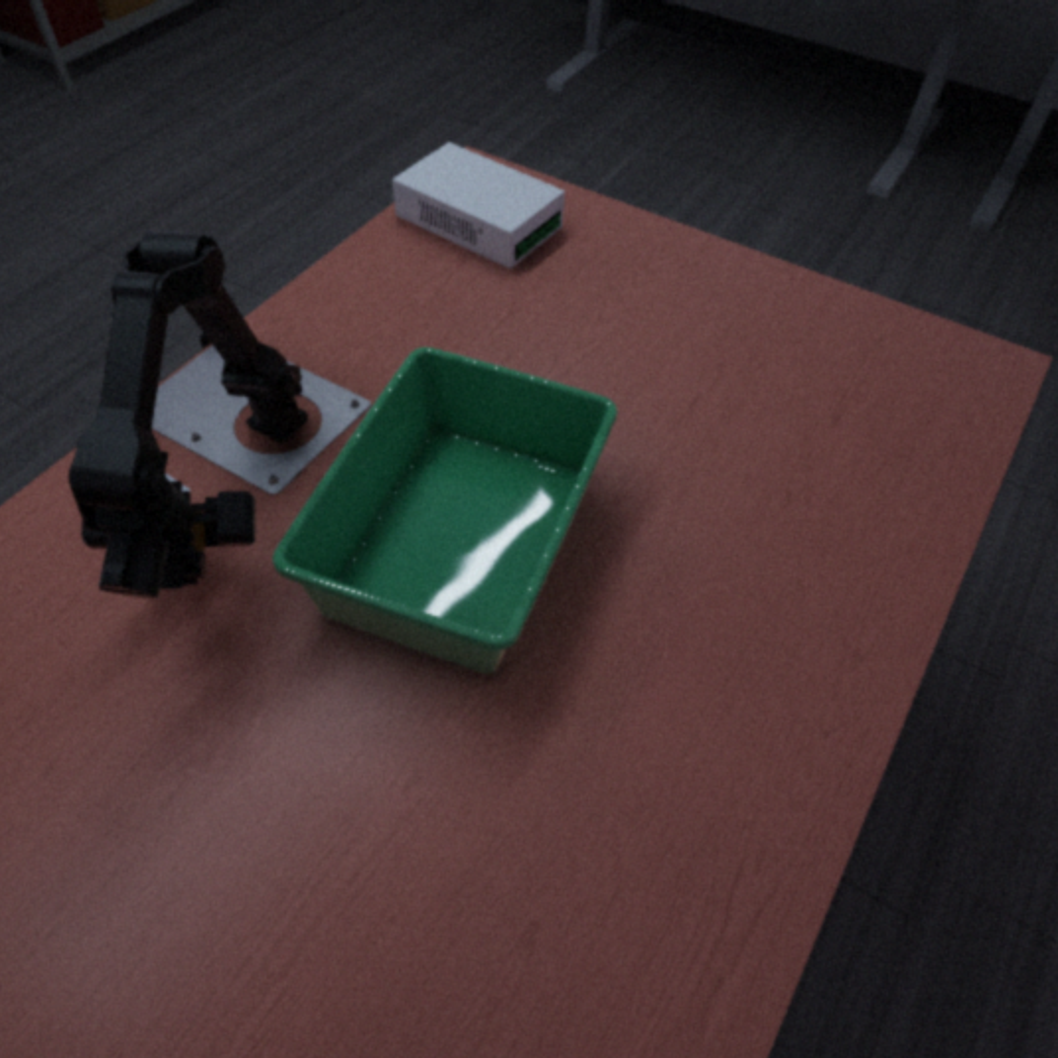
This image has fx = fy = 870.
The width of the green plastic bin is 30.1 centimeters.
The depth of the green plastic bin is 115.8 centimeters.
